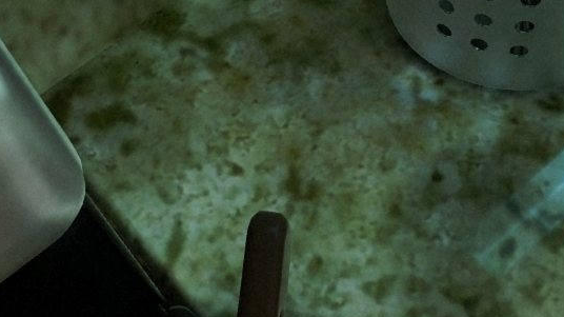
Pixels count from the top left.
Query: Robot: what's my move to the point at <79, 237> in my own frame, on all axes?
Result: Left by 0.051 metres / down by 0.070 metres / forward by 0.106 metres.
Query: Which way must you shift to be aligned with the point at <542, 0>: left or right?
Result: Right.
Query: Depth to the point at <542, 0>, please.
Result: 0.287 metres.
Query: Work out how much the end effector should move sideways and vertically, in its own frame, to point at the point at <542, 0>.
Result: Right by 0.104 metres / down by 0.022 metres.
